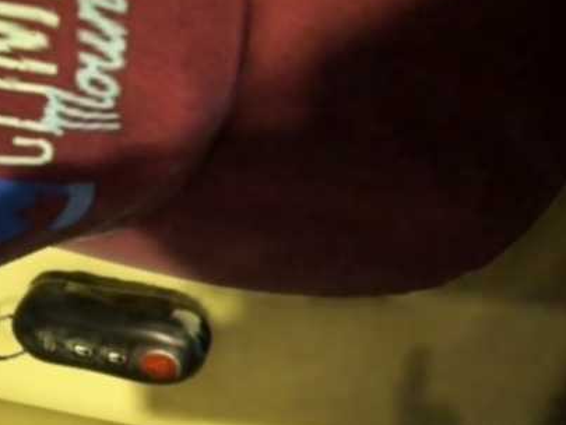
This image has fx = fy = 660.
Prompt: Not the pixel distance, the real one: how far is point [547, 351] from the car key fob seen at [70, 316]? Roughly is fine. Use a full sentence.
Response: Point [547, 351] and the car key fob seen at [70, 316] sit about 6 in from each other.

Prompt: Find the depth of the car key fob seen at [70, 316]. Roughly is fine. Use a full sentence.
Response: The car key fob seen at [70, 316] appears at a camera distance of 8 in.

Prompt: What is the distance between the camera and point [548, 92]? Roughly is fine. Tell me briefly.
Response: The camera sees point [548, 92] at a depth of 5 in.

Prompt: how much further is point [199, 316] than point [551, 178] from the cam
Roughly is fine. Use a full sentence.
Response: Along the depth axis, point [199, 316] lies beyond point [551, 178] by 3 in.

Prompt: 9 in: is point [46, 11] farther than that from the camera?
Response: Nope.

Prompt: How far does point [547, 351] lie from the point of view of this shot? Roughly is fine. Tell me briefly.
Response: The scene depth at point [547, 351] is 8 in.

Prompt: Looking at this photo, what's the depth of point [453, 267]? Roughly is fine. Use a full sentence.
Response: The distance between the camera and point [453, 267] comes out to 7 in.

